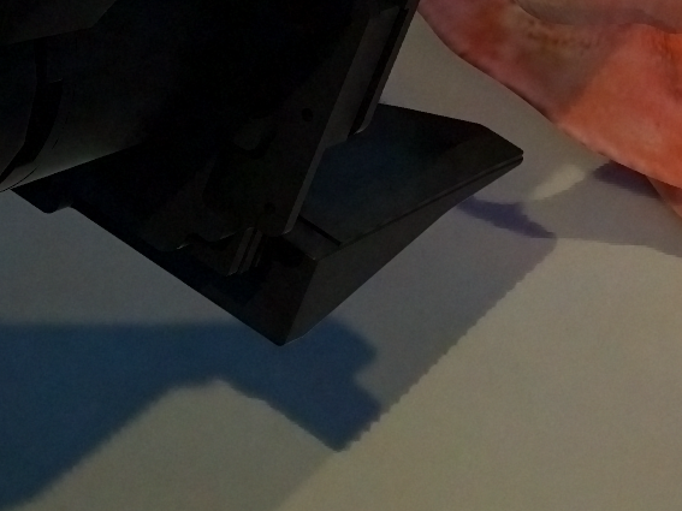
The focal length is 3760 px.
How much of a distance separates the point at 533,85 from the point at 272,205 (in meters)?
0.142

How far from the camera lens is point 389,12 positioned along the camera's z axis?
668 mm

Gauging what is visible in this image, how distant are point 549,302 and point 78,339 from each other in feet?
0.340

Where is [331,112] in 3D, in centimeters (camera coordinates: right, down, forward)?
(-0.2, -2.5, 66.8)

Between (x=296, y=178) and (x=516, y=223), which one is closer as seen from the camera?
(x=296, y=178)

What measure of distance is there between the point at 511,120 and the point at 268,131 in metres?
0.183

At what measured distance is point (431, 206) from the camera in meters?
0.732

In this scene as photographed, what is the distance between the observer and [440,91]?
85.0 centimetres

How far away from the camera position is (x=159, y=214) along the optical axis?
2.252 ft

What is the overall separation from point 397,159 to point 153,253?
5.5cm

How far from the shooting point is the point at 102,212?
0.693m

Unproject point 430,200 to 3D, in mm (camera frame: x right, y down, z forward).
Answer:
(17, -11, 731)

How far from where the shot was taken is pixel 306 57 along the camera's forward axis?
668 mm

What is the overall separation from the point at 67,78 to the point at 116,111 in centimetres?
2.0

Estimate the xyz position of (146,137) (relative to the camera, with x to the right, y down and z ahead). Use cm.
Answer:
(-3.5, -2.1, 67.5)

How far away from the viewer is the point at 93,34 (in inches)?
24.99

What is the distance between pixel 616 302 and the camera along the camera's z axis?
32.53 inches

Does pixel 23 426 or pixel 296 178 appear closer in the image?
pixel 296 178

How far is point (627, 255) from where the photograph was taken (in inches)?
32.79

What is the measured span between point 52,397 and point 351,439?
0.210 feet
